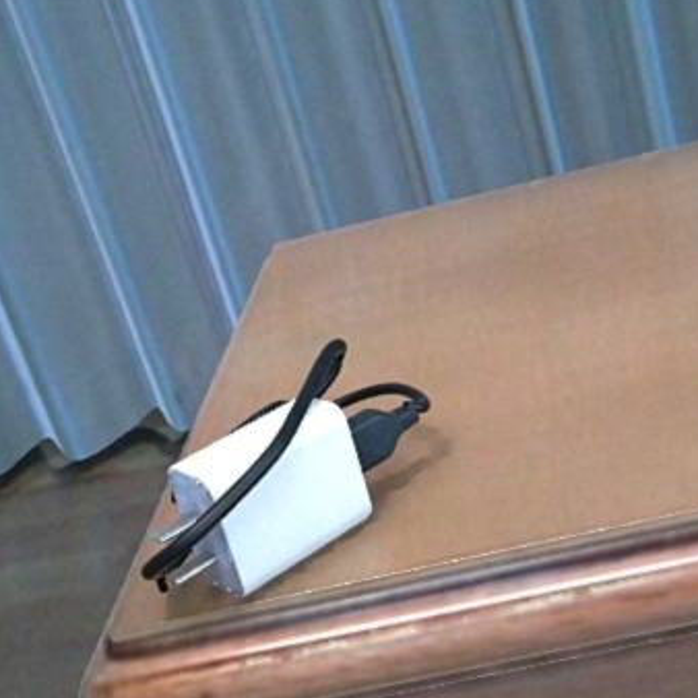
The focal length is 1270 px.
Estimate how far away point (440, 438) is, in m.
0.403
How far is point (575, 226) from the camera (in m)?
0.586
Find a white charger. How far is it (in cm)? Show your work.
Position in the image: (265, 548)
Edges: (228, 592), (352, 443)
Apparent span = sqrt((352 - 228)^2 + (592 - 443)^2) = 194 px
Real span ≈ 5.3 cm
Distance = focal length * real span / apparent span = 1270 * 5.3 / 194 = 34.7 cm
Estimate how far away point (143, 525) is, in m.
1.690
